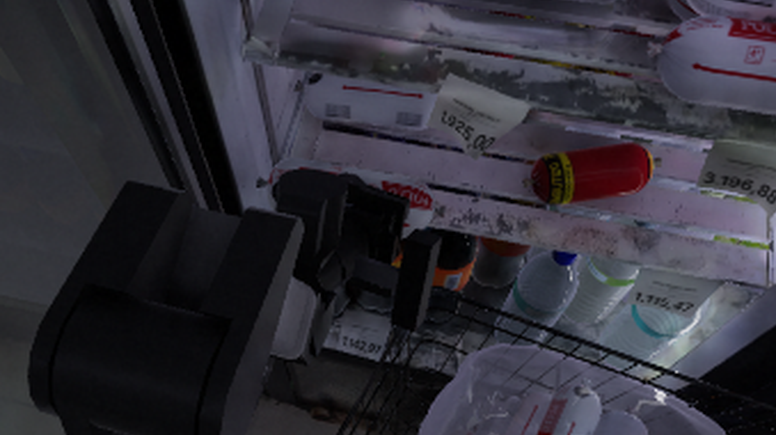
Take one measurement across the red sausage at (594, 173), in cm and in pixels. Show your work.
Real size ≈ 16.7 cm
Edges: (524, 183), (661, 164)
Size in pixels = √((661 - 524)² + (183 - 164)²) = 138 px
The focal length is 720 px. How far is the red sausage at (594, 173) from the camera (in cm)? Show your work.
Distance = focal length × real size / size in pixels = 720 × 16.7 / 138 = 87.1 cm
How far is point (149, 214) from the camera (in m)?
0.35
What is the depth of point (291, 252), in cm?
35.1
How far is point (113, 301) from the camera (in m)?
0.32
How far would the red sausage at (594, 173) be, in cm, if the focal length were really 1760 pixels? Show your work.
Distance = focal length × real size / size in pixels = 1760 × 16.7 / 138 = 213.0 cm
